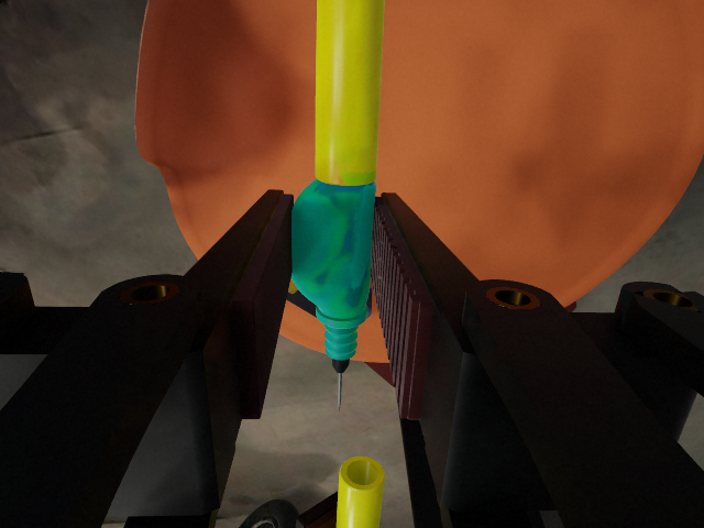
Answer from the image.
the yellow tool cap near [366, 487] or the spot at [424, 231] farther away - The yellow tool cap near [366, 487].
the spot at [529, 94] depth (from camera) - 206 millimetres.
distance between the spot at [612, 232] and the yellow tool cap near [366, 487] - 219 millimetres.
range to the spot at [563, 12] - 186 millimetres.
